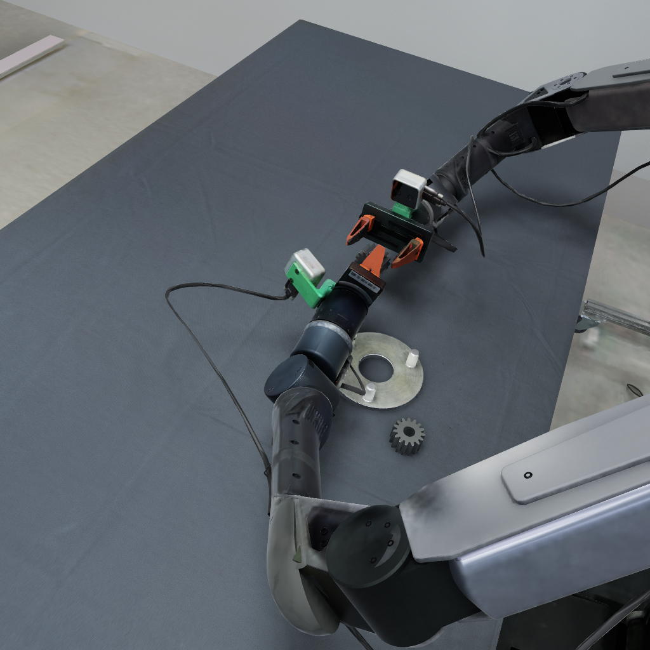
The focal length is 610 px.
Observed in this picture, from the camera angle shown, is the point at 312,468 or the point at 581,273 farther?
the point at 581,273

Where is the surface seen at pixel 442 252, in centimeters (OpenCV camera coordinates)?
(20.6, -12.8, 107.9)

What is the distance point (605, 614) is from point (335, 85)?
1291 millimetres

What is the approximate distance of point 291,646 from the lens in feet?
2.041

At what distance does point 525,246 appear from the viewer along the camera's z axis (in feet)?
3.672

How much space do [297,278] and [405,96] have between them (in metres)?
0.878

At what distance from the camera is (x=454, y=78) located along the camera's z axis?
155.5 cm

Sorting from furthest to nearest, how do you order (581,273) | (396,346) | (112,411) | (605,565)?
(581,273) > (396,346) > (112,411) > (605,565)

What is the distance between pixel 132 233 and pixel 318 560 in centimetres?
73.6

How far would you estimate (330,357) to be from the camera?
68.5cm

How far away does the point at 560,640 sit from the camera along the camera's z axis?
121.7cm

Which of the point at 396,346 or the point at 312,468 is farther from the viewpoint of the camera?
the point at 396,346

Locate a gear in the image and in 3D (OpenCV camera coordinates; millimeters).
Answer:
(401, 437), at (97, 143, 777)

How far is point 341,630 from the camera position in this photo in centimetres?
63.9

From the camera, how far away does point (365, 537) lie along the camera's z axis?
0.418 metres

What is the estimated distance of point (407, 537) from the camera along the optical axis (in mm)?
401

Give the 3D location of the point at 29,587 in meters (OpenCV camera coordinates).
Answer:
(-0.303, 0.269, 0.629)

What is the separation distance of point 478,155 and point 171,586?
2.558ft
